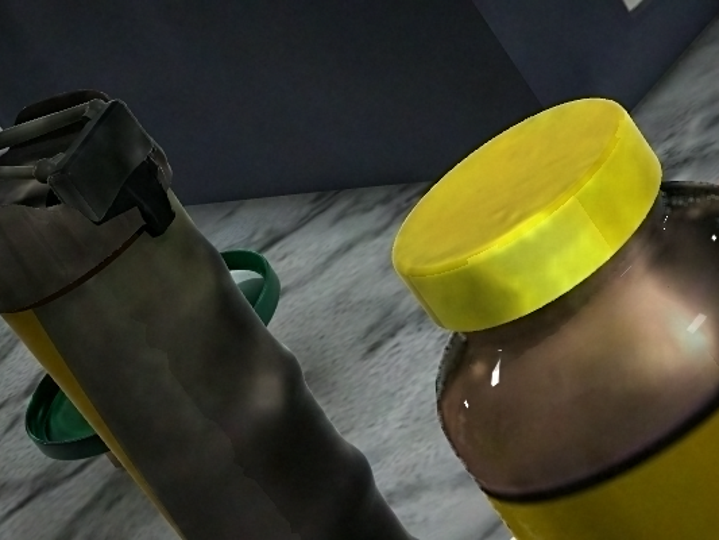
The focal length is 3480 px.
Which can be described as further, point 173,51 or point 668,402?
point 173,51

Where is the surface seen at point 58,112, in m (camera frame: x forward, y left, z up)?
(0.733, 0.063, 0.033)

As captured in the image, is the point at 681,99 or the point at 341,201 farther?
the point at 341,201

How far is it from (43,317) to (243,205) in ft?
1.679

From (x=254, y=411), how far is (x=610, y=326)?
0.104m

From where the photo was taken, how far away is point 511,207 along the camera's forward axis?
67.0 centimetres

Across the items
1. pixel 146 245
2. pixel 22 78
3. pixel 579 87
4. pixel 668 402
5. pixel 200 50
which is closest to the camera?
pixel 668 402

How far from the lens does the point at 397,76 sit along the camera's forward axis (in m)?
1.113

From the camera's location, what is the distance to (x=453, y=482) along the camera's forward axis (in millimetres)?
964

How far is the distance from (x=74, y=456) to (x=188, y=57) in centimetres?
19.1

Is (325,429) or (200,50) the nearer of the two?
(325,429)

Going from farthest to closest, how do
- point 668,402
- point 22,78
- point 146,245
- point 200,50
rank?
point 22,78
point 200,50
point 146,245
point 668,402

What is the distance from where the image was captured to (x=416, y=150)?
1138 millimetres

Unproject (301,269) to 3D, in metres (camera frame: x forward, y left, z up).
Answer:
(1.154, 0.019, 0.000)

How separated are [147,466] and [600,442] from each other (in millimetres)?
121

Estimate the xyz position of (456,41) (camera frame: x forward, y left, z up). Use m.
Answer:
(1.079, -0.030, 0.071)

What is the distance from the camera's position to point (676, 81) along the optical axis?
3.609 ft

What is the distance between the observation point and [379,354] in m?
1.062

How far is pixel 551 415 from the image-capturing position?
0.664 m

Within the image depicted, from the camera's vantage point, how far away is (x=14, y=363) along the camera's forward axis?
4.063ft

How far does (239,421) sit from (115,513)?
1.153ft

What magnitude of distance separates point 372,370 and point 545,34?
0.118 metres

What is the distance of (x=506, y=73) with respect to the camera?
1.075 metres
